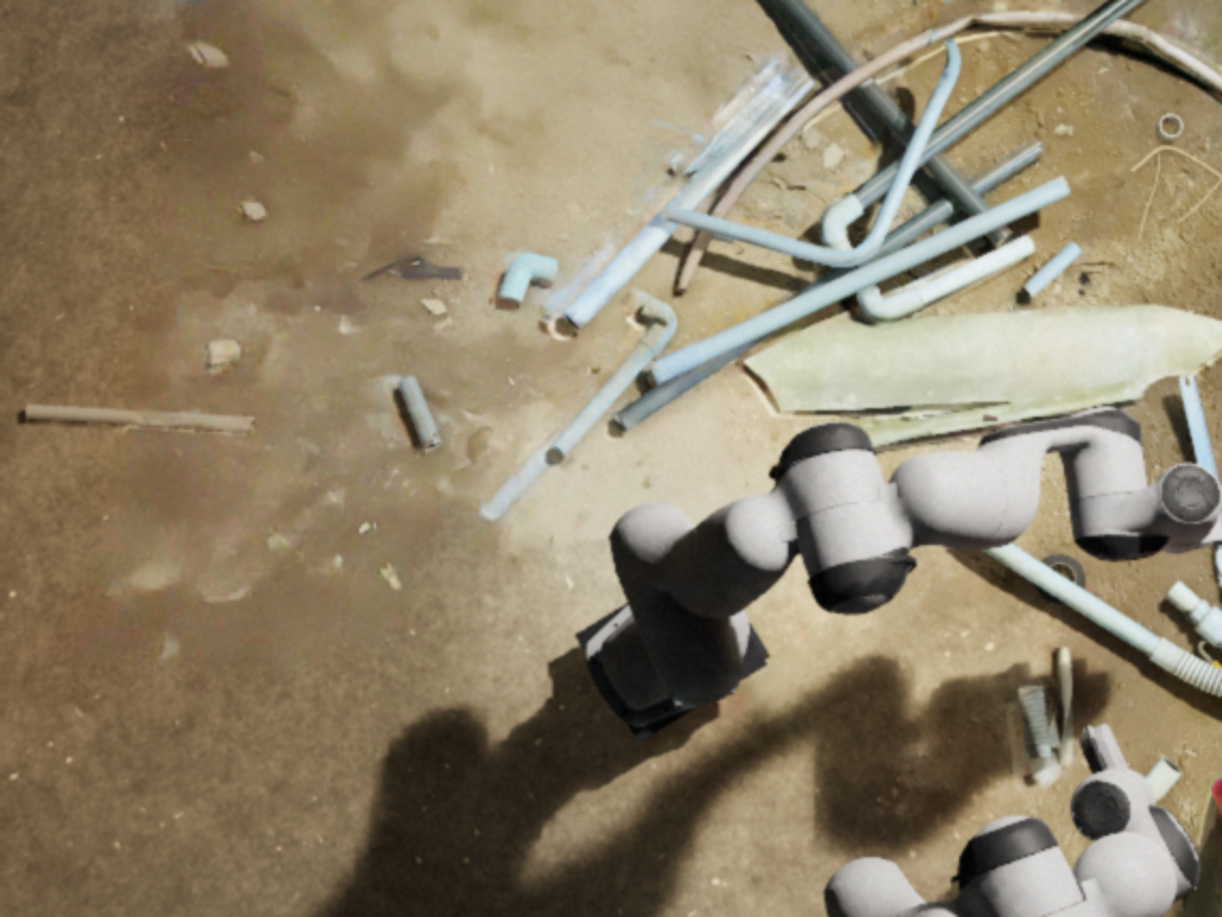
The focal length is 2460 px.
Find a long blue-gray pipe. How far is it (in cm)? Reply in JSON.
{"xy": [988, 221], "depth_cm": 343.6}
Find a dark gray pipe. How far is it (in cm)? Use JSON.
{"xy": [793, 11], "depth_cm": 350.7}
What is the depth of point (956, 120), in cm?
346.0
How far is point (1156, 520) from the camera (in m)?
2.89
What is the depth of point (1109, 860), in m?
2.63
